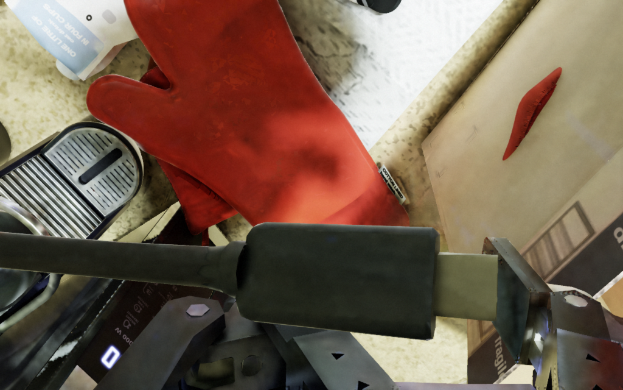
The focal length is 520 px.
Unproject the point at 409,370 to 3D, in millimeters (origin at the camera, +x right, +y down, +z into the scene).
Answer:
(125, 223, 664)

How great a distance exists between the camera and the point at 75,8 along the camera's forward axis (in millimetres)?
453

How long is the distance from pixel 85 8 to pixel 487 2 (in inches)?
13.85

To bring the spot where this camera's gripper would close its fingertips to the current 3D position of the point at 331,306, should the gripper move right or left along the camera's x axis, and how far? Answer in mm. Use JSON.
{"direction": "left", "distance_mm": 24}

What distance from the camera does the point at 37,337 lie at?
434 mm

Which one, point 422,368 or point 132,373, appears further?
point 422,368

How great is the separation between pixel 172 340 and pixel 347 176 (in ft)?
1.377

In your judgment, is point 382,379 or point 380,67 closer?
point 382,379

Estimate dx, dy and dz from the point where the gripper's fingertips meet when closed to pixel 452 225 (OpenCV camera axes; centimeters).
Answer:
(7.5, 0.1, 19.9)

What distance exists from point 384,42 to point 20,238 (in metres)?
0.441

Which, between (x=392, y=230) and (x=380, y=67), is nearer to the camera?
(x=392, y=230)

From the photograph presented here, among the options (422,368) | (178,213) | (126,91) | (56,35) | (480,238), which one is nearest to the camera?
(480,238)

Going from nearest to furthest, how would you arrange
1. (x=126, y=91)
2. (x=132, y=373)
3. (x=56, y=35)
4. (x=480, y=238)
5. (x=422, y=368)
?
(x=132, y=373) → (x=480, y=238) → (x=126, y=91) → (x=56, y=35) → (x=422, y=368)

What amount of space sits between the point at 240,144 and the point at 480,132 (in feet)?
0.689

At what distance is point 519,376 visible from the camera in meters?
0.293

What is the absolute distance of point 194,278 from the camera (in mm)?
77

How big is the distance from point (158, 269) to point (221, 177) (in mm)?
423

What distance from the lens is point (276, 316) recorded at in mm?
71

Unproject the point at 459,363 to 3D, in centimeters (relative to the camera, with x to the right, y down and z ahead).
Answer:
(18.4, 21.0, 64.8)

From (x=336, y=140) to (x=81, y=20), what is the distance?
0.253 metres

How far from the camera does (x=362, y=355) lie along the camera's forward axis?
95mm

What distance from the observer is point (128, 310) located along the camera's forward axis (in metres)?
0.411

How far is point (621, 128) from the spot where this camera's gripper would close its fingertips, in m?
0.164

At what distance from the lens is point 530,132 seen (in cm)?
34.0

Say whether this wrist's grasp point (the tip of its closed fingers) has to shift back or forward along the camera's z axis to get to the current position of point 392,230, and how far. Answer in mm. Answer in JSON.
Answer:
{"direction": "back", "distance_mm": 103}

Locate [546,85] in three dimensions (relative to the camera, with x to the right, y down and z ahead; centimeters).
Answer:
(15.7, -7.3, 34.6)

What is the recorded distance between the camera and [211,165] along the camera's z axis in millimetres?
484
